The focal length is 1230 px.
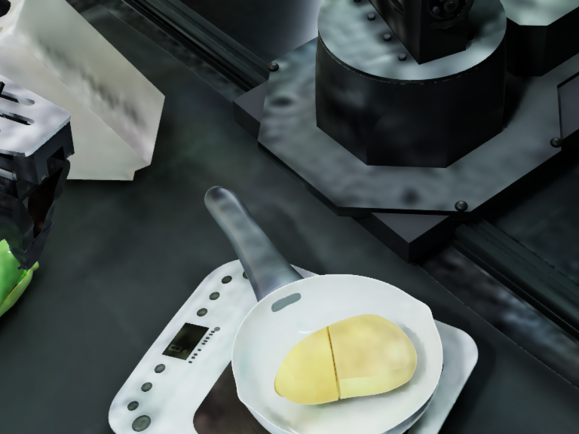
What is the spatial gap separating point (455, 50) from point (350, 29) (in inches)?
2.81

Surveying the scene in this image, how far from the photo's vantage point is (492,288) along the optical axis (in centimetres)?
79.0

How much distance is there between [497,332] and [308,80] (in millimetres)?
236

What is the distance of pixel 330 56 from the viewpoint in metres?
0.788

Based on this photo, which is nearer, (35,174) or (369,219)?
(35,174)

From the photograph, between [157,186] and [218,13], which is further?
[218,13]

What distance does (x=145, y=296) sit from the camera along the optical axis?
31.49 inches

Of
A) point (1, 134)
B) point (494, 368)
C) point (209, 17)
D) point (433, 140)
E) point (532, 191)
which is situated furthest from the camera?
point (209, 17)

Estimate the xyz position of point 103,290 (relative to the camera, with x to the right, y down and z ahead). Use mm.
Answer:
(-121, 48, 805)

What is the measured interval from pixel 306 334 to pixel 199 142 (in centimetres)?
22.6

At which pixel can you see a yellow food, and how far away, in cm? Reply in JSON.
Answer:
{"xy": [341, 353], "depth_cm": 66.6}

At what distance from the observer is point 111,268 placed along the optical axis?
81.8 cm

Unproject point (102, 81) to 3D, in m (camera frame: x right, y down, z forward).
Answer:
(-0.128, -0.093, 0.844)

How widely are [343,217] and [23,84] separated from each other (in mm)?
231

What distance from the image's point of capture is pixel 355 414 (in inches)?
26.98

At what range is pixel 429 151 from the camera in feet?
2.629

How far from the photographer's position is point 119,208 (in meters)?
0.856

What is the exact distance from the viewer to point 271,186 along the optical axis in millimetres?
863
